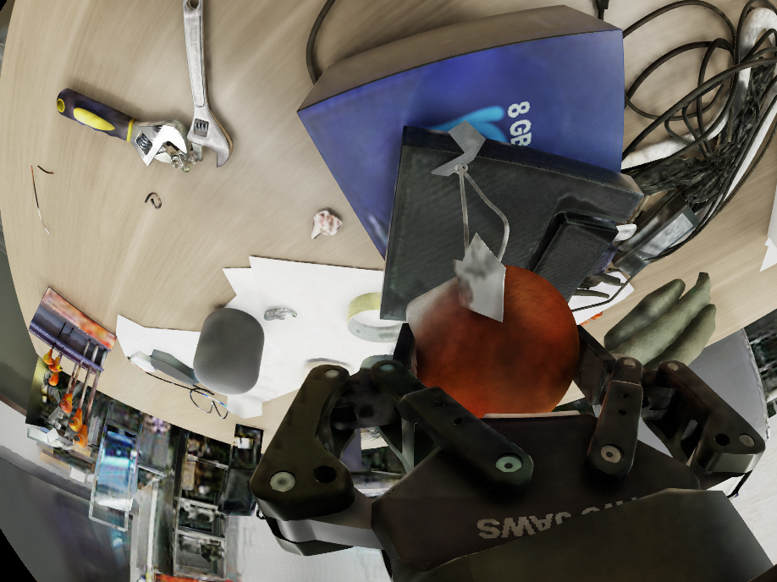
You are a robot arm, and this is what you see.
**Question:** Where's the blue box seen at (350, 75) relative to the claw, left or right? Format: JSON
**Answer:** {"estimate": "left"}

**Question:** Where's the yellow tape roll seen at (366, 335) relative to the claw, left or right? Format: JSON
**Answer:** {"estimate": "left"}

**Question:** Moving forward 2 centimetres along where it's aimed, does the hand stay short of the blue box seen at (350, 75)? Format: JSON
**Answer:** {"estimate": true}

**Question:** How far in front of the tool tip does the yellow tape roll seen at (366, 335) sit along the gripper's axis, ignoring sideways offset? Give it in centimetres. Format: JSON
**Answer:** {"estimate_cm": 26.0}

